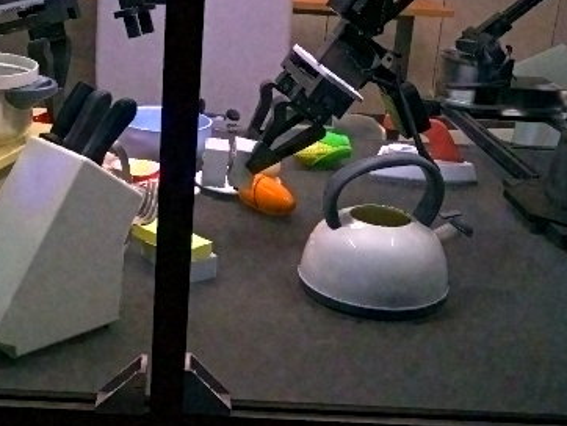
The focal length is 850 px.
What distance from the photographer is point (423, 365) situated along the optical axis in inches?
24.99

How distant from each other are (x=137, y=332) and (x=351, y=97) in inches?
10.53

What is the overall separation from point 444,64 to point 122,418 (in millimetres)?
1058

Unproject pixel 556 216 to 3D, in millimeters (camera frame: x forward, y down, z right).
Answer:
(916, 3, 283)

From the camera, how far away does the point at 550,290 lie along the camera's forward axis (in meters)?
0.787

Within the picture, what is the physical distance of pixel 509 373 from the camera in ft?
2.089

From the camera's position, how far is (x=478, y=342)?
67.8 centimetres

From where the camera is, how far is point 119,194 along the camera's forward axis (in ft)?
1.986

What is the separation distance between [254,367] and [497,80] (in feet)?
3.056

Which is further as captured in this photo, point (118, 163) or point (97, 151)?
point (118, 163)

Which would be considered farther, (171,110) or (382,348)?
(382,348)

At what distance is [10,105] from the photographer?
66.9 cm

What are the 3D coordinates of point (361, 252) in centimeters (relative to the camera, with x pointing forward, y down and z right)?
(68.8, 3.2, 6.1)

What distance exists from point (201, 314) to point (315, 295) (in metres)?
0.098

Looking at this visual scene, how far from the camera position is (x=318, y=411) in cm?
53.6

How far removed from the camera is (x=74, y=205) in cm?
57.8

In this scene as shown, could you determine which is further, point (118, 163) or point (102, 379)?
point (118, 163)
